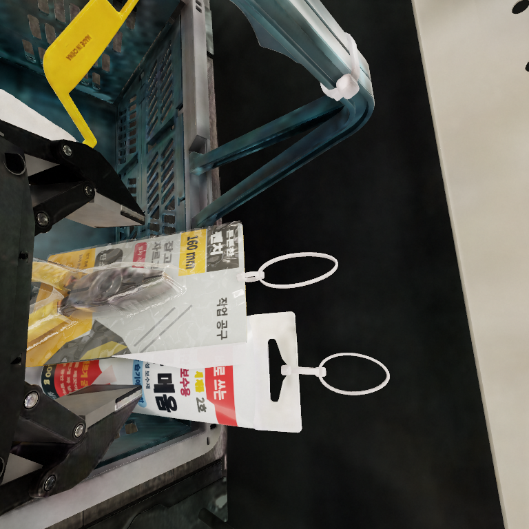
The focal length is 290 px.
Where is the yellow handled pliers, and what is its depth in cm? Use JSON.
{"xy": [162, 317], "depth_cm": 15.2}
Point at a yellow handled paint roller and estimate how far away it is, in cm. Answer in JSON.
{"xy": [87, 40], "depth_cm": 18.8}
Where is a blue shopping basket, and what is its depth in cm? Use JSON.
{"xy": [346, 111], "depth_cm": 10.7}
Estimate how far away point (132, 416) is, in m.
0.186
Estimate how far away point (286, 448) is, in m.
0.274
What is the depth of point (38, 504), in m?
0.104
